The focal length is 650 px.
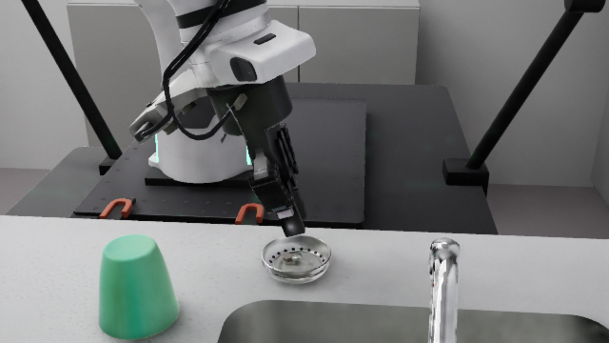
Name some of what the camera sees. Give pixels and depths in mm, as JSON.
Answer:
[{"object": "green cup", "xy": [125, 295], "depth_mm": 598}, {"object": "tap spout", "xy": [441, 260], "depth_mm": 475}, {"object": "drain strainer", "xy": [302, 259], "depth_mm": 728}]

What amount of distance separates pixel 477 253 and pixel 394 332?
0.484 feet

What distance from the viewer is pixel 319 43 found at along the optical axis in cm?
217.9

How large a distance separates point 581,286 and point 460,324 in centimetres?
14.2

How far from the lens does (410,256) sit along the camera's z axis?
739 mm

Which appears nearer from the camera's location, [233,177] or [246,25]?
[246,25]

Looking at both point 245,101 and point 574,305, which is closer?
point 245,101

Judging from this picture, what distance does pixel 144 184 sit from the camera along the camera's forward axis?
1015 mm

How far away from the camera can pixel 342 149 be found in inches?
44.72

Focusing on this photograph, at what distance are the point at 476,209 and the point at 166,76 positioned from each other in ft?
1.937

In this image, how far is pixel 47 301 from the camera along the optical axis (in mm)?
668

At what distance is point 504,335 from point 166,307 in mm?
340

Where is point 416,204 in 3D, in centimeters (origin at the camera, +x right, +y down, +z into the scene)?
(17.6, 5.2, 101.7)

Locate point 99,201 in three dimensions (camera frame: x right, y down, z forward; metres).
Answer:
(-0.305, 0.045, 0.964)

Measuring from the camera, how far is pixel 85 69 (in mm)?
2302

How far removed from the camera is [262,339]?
2.242ft

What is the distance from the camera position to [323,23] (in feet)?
7.052

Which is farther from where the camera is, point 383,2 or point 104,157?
point 383,2
